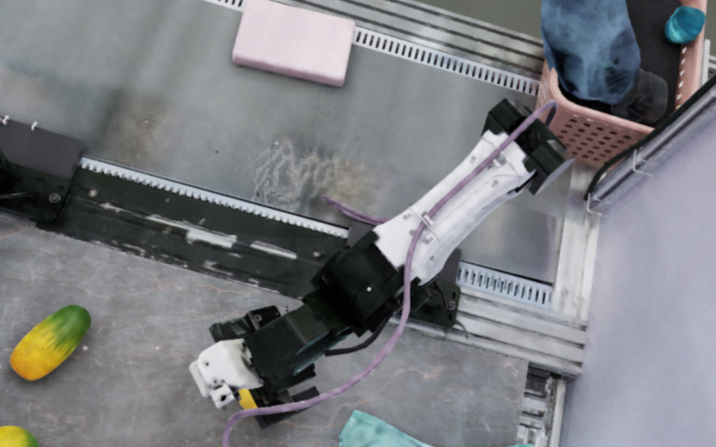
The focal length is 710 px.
Operator: From where this photo was taken, how far away is the pink rectangular block at pixel <320, 50> in centimetres? Answer in JSON.
Robot: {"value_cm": 120.5}
Operator: How far does point <395, 130> lie from the point of view of this shot in centimetres? Answer in JSON.
Robot: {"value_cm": 120.1}
Operator: distance from camera to point <264, 180> in centimetres? Answer in JSON.
Robot: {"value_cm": 113.3}
Operator: Of point <162, 435> and point <335, 210>, which lies nearer to the camera? Answer in JSON.
Robot: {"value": "point <162, 435>"}
Operator: How far do you reckon the pink rectangular block at pixel <320, 50> is from point <102, 114> in centimetres? Answer in JSON.
Robot: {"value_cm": 36.9}
Operator: distance from camera to point <102, 114> in centimetres? Answer in JSON.
Robot: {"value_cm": 113.7}
Operator: What's the camera depth reading for point <515, 284> in centimetres? Answer in JSON.
Robot: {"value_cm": 112.9}
Operator: What's the spatial distance between point <204, 135> and point <395, 130> in centimetres? Answer in JSON.
Robot: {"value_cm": 31.4}
